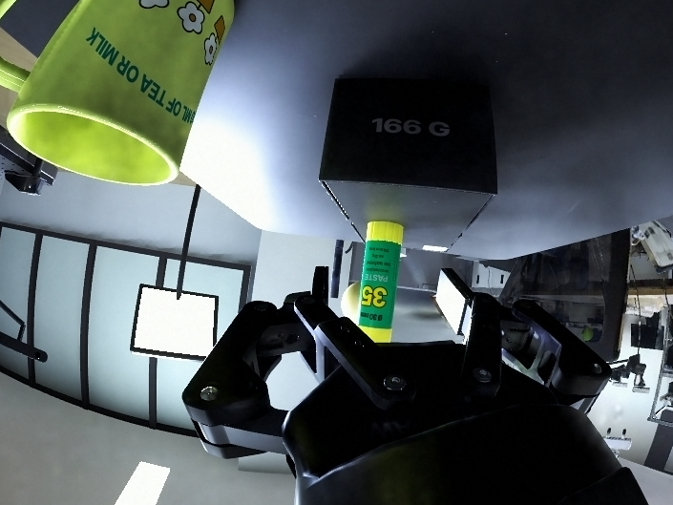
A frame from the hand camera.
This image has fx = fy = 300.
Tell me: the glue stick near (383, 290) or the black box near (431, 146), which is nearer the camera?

black box

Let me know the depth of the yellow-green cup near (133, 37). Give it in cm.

6.8

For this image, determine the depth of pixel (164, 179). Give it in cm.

12.5

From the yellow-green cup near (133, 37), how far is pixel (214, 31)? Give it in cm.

4.6

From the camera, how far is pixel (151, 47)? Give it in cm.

7.5

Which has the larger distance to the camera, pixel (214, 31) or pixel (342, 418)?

pixel (214, 31)

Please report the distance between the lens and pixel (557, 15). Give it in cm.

8.4

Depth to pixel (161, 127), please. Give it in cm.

8.8

